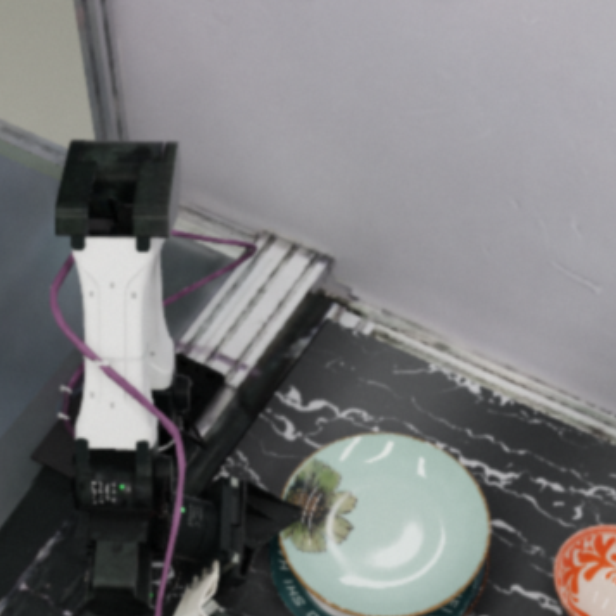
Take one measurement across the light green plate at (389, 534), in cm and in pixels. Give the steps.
Actual span ≈ 18.8 cm
Edges: (288, 527), (489, 527)
Span in the image = 489 - 288 = 201 px
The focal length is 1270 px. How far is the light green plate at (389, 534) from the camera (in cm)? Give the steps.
Distance = focal length · actual span / span in the image = 1270 · 18.8 / 201 = 118.8 cm
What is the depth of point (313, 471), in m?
1.253
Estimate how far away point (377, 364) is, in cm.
139.3
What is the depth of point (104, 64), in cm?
141.6
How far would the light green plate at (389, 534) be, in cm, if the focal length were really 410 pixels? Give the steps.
Distance = focal length · actual span / span in the image = 410 · 18.8 / 201 = 38.3 cm
